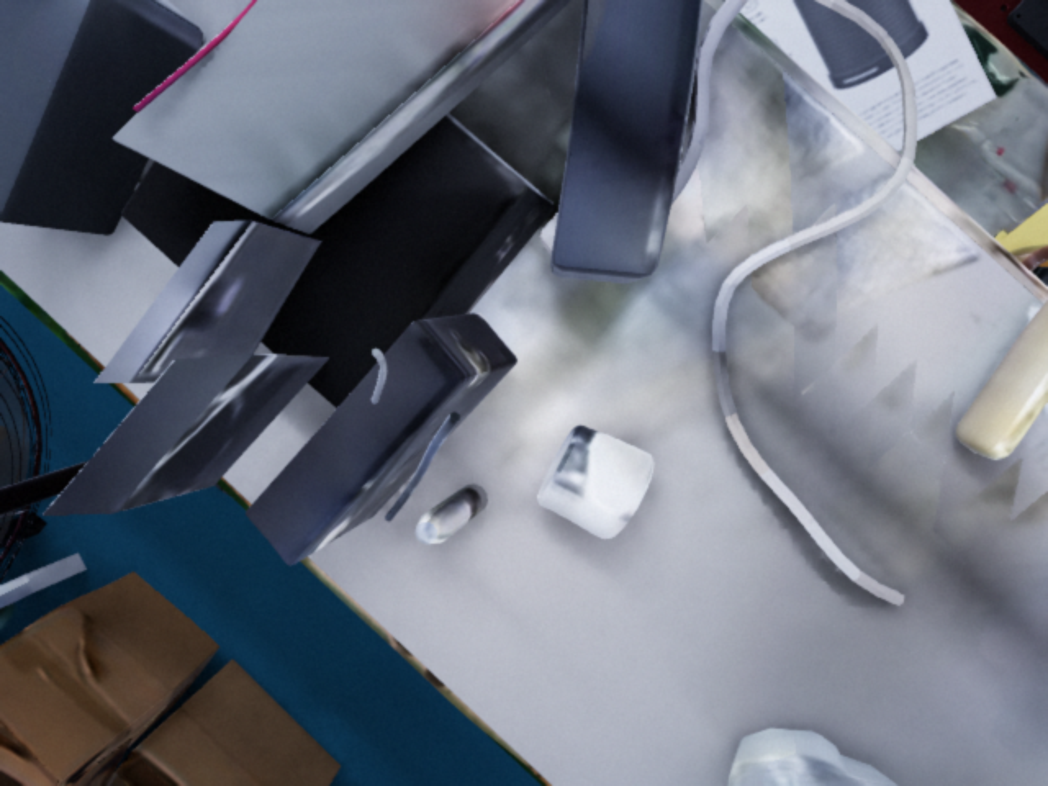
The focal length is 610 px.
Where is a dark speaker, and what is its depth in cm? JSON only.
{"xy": [605, 164], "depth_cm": 26.9}
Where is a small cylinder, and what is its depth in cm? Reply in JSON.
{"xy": [472, 495], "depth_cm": 35.2}
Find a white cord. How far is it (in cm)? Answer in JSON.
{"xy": [821, 231], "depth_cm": 30.9}
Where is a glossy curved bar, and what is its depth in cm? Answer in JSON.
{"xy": [1025, 383], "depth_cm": 29.3}
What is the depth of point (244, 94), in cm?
25.1
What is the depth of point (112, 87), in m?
0.318
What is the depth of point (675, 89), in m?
0.261
